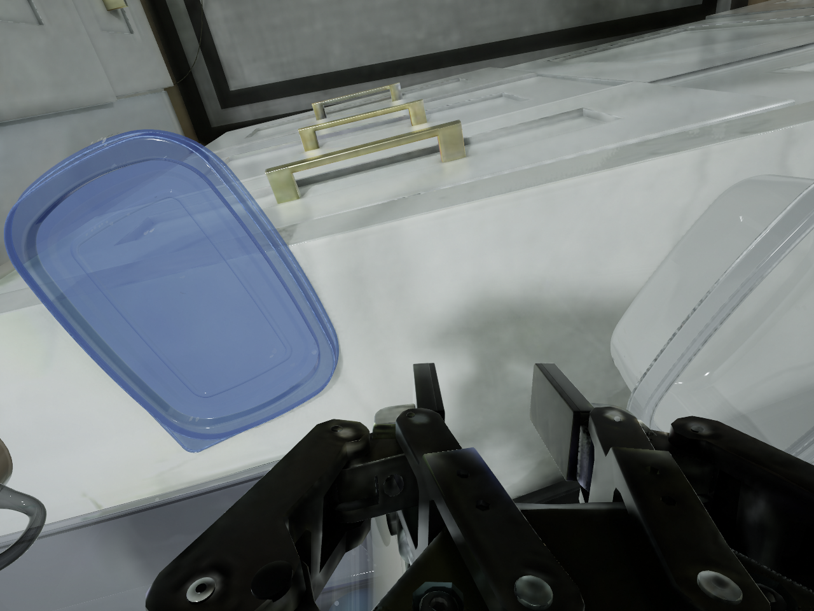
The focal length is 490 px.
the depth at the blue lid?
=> about 25 centimeters
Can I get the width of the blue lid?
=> about 16 centimeters
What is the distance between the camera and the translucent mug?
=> about 25 centimeters
